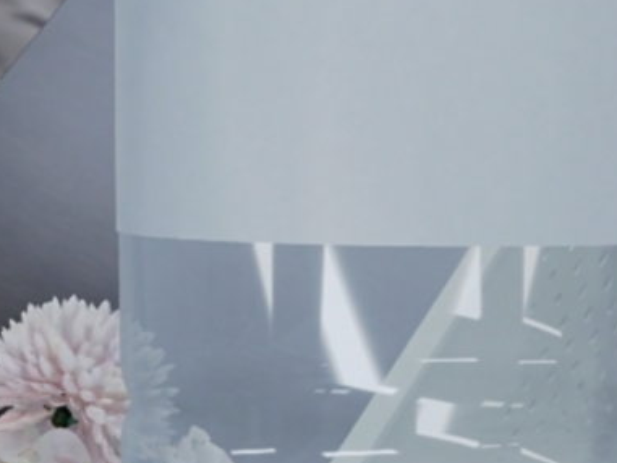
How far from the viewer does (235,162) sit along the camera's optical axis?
0.119 m

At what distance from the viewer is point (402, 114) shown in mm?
113

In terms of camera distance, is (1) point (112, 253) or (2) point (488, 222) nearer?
(2) point (488, 222)

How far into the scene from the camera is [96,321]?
0.414m

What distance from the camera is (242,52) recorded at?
0.118m

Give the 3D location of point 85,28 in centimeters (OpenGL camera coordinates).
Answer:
(-9.9, 9.0, -60.8)

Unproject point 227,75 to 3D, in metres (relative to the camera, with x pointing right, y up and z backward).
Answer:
(-0.007, 0.014, -0.119)

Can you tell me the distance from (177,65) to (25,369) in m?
0.308

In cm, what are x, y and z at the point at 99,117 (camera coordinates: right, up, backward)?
(-8.9, 4.8, -57.8)

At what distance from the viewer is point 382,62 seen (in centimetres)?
11.3

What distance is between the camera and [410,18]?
0.370ft

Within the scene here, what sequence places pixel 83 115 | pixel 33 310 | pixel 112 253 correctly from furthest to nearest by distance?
1. pixel 83 115
2. pixel 112 253
3. pixel 33 310

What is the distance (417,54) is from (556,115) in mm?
13

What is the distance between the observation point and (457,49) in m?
0.113

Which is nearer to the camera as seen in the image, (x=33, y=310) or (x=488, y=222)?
(x=488, y=222)

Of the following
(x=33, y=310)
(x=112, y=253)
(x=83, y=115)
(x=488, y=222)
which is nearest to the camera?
(x=488, y=222)

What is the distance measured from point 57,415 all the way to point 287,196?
0.320m

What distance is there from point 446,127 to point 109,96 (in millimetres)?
482

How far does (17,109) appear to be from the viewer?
594 mm

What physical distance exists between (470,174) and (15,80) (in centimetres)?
51.4

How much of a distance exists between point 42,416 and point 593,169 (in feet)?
1.076

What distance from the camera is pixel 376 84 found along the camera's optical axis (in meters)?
0.113
